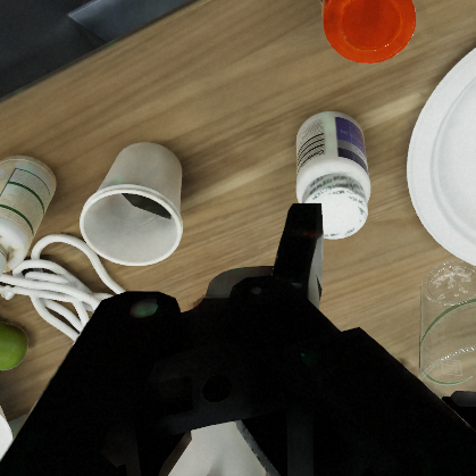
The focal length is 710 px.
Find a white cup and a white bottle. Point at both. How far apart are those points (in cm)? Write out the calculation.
White cup: at (118, 234), depth: about 47.2 cm
White bottle: at (23, 178), depth: about 46.6 cm
Gap in the image plane: about 7.1 cm
Depth gap = 47.2 - 46.6 = 0.6 cm
Distance = sqrt(gap in the image plane^2 + depth gap^2) = sqrt(7.1^2 + 0.6^2) = 7.1 cm
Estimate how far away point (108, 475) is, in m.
0.08
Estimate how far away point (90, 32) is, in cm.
129.9
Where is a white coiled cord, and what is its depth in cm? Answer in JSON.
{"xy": [68, 290], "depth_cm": 52.3}
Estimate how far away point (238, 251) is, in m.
0.54
